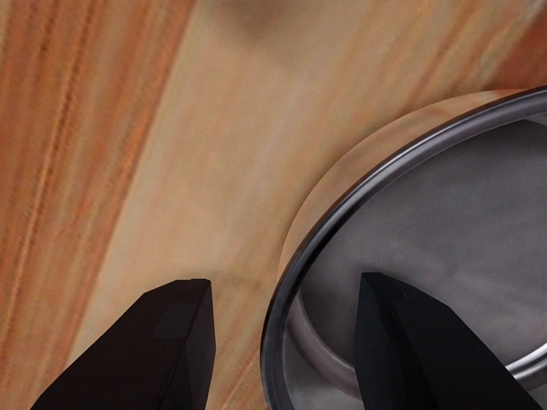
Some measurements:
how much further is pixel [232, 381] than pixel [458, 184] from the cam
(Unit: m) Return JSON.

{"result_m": 0.026}

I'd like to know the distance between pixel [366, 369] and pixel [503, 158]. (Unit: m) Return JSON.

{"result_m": 0.055}

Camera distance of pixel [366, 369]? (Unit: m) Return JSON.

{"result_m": 0.071}

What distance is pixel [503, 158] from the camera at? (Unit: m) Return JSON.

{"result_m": 0.080}

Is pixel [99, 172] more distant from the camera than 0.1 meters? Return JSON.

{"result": false}

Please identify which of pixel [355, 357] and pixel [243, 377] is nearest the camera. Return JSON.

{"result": "pixel [355, 357]"}

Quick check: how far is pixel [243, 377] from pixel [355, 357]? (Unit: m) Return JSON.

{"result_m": 0.043}

